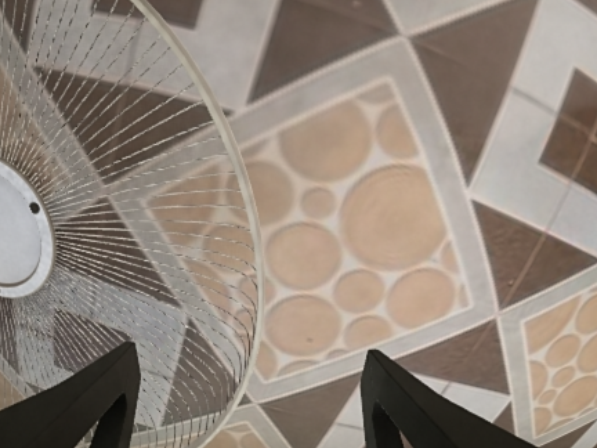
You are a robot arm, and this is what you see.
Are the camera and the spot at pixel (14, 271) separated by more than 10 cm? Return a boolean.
true
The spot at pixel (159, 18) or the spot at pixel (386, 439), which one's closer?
spot at pixel (386, 439)
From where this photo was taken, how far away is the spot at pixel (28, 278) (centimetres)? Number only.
28.7
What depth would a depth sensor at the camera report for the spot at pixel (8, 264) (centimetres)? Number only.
28.5
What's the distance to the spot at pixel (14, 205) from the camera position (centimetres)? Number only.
26.5
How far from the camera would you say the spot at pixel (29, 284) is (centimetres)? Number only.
28.7
